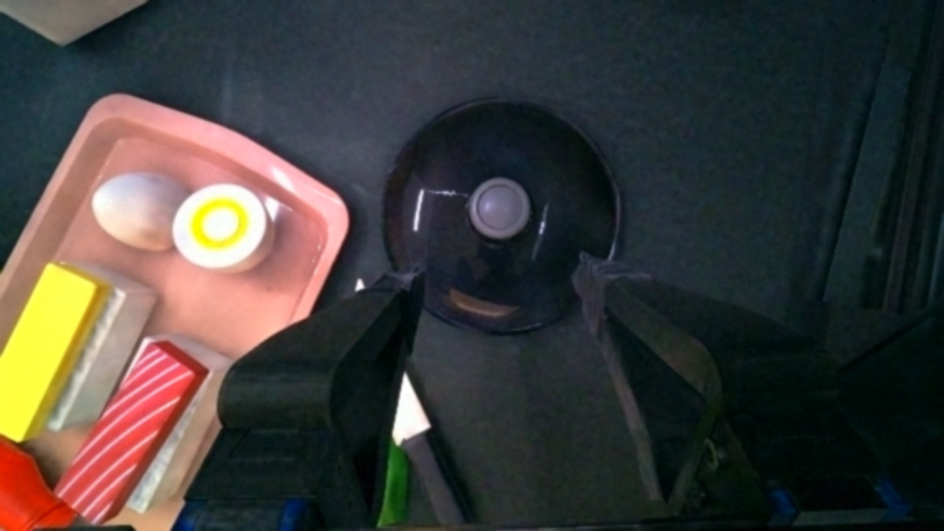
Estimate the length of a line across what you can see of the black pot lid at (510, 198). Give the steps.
True span ≈ 11.7 cm
Edge pixels: (429, 314), (569, 117)
Span in pixels = √((569 − 429)² + (314 − 117)²) = 242 px
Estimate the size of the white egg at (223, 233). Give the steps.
True span ≈ 4.1 cm
Edge pixels: (223, 184), (223, 272)
Span in pixels = 272 − 184 = 88 px
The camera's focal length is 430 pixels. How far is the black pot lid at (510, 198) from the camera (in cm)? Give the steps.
Depth = focal length × true span / span in pixels = 430 × 11.7 / 242 = 20.8 cm
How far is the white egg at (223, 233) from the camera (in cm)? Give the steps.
Depth = focal length × true span / span in pixels = 430 × 4.1 / 88 = 20.0 cm
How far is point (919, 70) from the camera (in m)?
0.212
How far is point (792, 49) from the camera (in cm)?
21.8
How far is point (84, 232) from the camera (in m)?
0.227
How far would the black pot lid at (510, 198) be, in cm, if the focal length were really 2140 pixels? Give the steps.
Depth = focal length × true span / span in pixels = 2140 × 11.7 / 242 = 103.5 cm
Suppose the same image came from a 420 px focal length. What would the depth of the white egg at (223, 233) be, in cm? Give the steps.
Depth = focal length × true span / span in pixels = 420 × 4.1 / 88 = 19.6 cm
